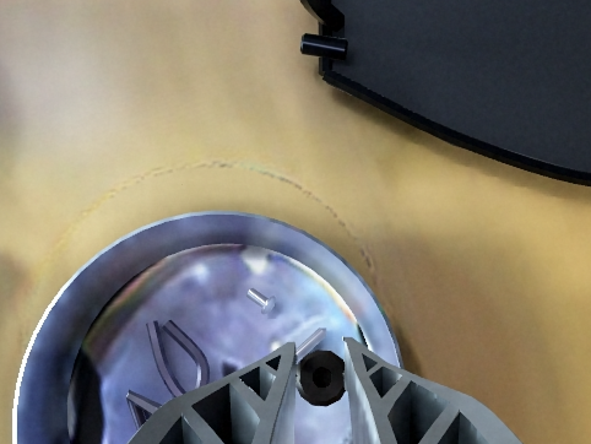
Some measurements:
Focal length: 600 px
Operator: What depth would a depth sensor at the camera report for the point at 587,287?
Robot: 16 cm
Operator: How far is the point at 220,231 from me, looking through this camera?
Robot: 16 cm
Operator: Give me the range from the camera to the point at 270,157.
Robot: 17 cm
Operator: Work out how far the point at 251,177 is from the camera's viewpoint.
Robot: 17 cm
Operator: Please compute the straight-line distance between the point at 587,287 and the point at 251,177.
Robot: 10 cm
